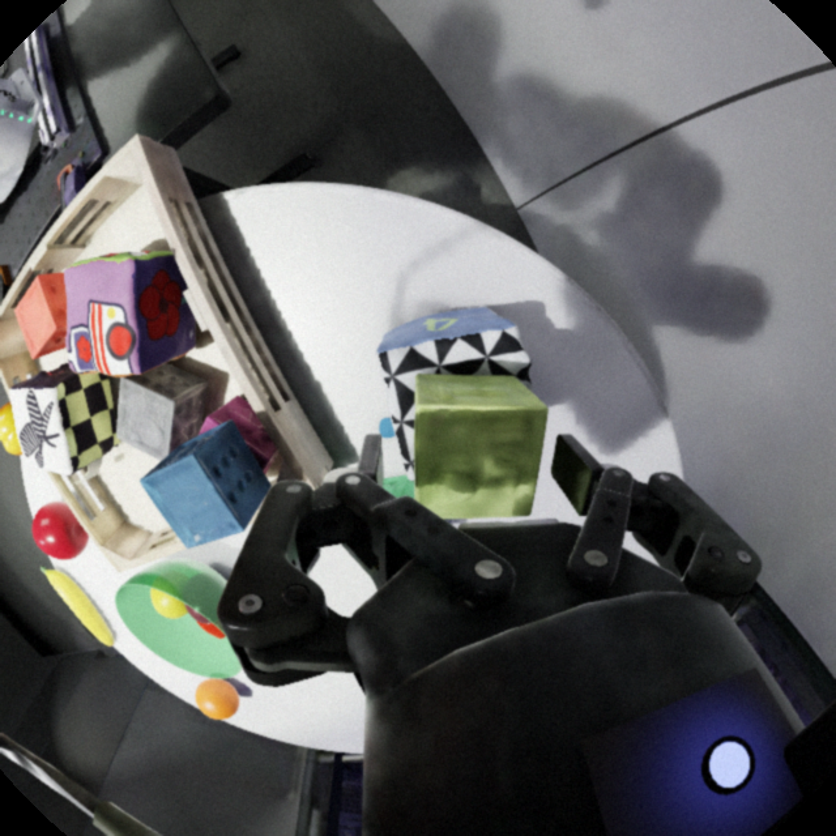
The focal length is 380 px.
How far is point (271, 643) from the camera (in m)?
0.064
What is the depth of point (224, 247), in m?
0.238
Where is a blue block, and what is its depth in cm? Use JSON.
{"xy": [213, 470], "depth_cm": 19.2}
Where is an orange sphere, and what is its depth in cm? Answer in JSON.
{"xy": [216, 702], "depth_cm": 38.4}
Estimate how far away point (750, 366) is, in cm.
45.4
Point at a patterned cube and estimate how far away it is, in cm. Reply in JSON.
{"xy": [469, 340], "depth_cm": 18.9}
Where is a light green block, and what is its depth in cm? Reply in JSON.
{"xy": [457, 431], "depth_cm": 15.0}
